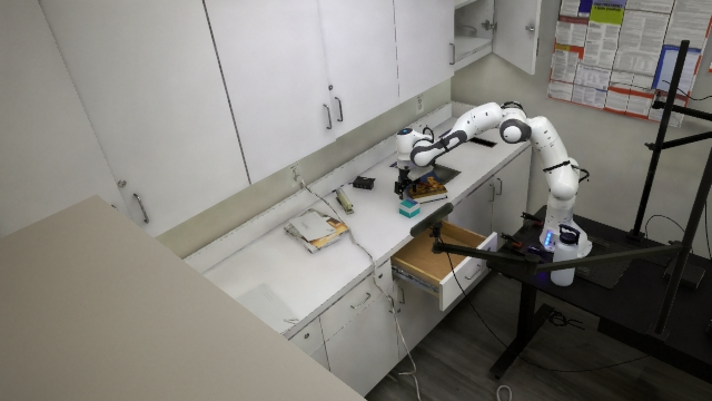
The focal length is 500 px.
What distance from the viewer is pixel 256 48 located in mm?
1740

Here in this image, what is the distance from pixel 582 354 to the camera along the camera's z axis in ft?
8.91

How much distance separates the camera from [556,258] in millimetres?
2074

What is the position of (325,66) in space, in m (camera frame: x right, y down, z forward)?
(-0.121, -0.530, 1.985)

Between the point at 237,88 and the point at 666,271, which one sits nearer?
the point at 237,88

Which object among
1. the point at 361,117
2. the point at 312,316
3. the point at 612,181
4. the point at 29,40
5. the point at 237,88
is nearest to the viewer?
the point at 29,40

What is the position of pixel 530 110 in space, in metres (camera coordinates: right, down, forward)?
(1.033, -0.531, 2.975)

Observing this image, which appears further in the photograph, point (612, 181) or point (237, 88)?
point (612, 181)

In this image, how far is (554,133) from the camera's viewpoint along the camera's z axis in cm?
203.5

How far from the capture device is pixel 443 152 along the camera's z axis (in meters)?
2.14

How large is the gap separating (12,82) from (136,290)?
2.739 ft

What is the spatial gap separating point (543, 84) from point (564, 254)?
3.970 ft

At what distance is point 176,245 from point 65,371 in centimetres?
154.3

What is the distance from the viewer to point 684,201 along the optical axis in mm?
2597

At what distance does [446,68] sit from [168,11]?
1.52 meters

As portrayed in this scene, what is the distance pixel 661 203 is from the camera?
2.69 metres

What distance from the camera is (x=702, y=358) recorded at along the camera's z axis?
1769mm
